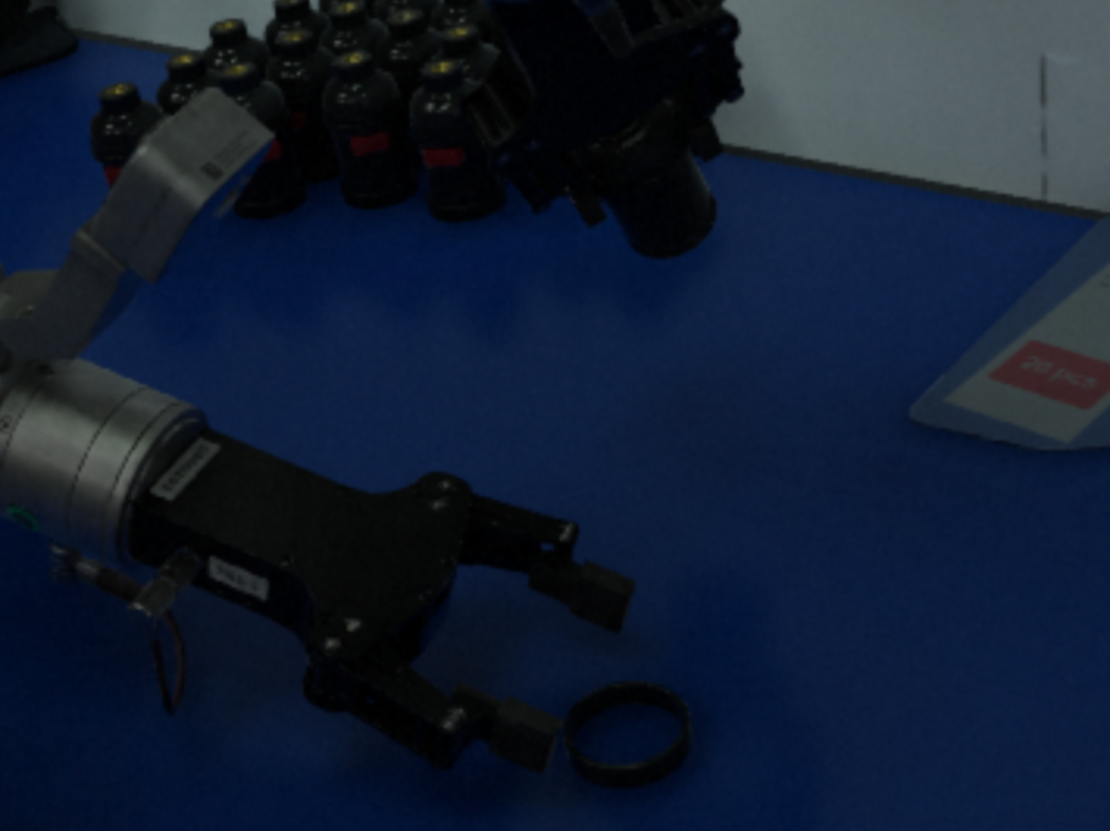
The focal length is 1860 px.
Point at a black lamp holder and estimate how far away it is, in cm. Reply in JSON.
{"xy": [376, 139], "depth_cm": 90.7}
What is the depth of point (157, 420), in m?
0.583
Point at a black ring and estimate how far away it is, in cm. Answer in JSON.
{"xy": [598, 698], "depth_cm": 59.4}
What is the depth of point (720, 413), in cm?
73.2
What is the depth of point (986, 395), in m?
0.712
